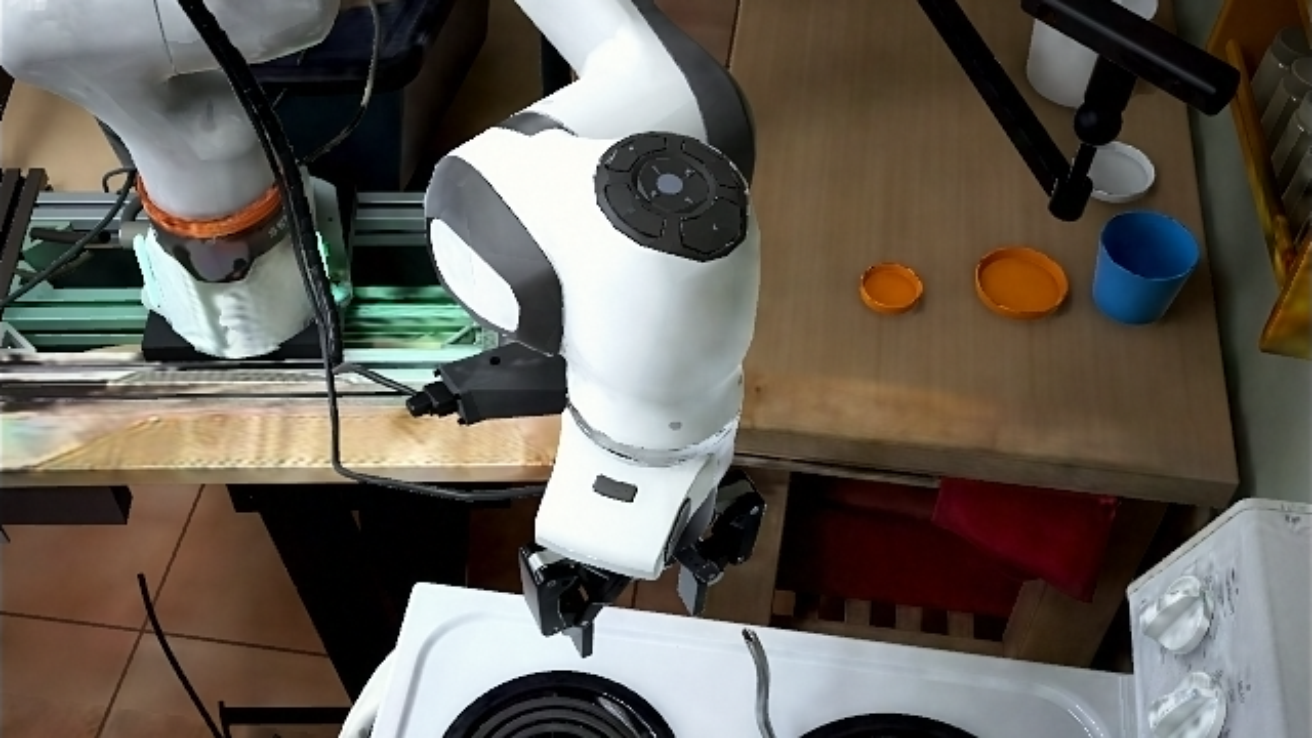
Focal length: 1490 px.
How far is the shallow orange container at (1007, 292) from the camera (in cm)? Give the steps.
Actual size: about 8.9 cm
Opposite edges: (975, 282), (1068, 282)
Apparent size = 1068 - 975 = 93 px
Distance = focal length * actual size / apparent size = 1490 * 8.9 / 93 = 142.6 cm
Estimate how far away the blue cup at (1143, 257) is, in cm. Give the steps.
Actual size: about 11.1 cm
Opposite edges: (1113, 319), (1165, 215)
Apparent size = sqrt((1165 - 1113)^2 + (319 - 215)^2) = 116 px
Distance = focal length * actual size / apparent size = 1490 * 11.1 / 116 = 142.6 cm
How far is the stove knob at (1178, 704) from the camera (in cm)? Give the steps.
Actual size: about 4.8 cm
Opposite edges: (1150, 704), (1227, 704)
Apparent size = 1227 - 1150 = 77 px
Distance = focal length * actual size / apparent size = 1490 * 4.8 / 77 = 92.9 cm
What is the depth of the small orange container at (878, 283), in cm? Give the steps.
Actual size: about 6.0 cm
Opposite edges: (861, 289), (921, 289)
Apparent size = 921 - 861 = 60 px
Distance = focal length * actual size / apparent size = 1490 * 6.0 / 60 = 149.0 cm
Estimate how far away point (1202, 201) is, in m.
1.61
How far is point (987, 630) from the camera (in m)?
2.19
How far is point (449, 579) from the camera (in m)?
2.10
